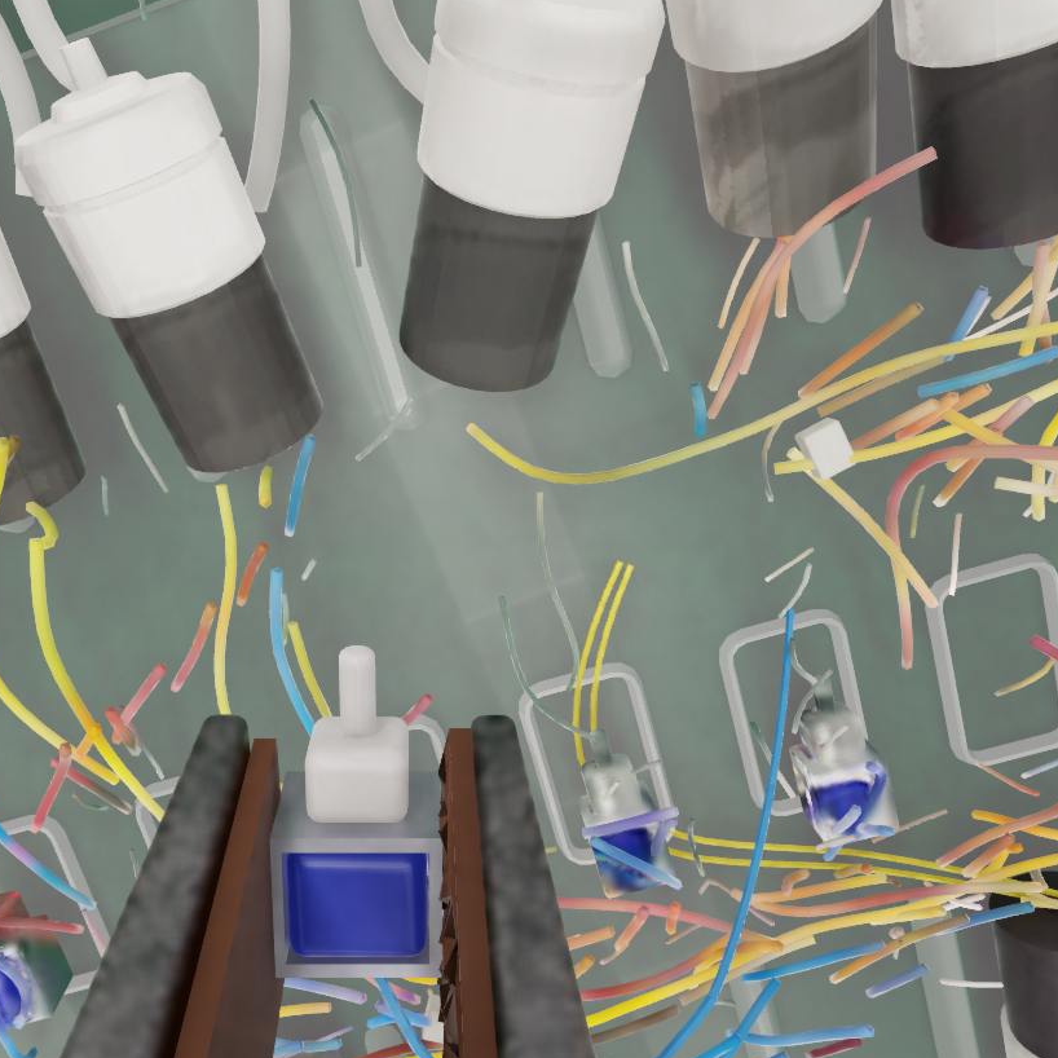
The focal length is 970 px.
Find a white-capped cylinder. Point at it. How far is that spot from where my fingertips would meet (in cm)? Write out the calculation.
Where the fingertips would meet: pixel (362, 831), depth: about 9.3 cm
White-capped cylinder: pixel (538, 48), depth: about 10.7 cm
Ahead = object depth - fingertip depth = 10.7 - 9.3 = 1.4 cm
Right of the fingertips: about 1.9 cm
Down from the fingertips: about -8.3 cm
Distance = sqrt(ahead^2 + right^2 + down^2) = sqrt(1.4^2 + 1.9^2 + (-8.3)^2) = 8.6 cm
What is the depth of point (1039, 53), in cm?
12.2
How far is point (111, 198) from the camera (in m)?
0.122
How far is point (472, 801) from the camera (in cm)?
7.8
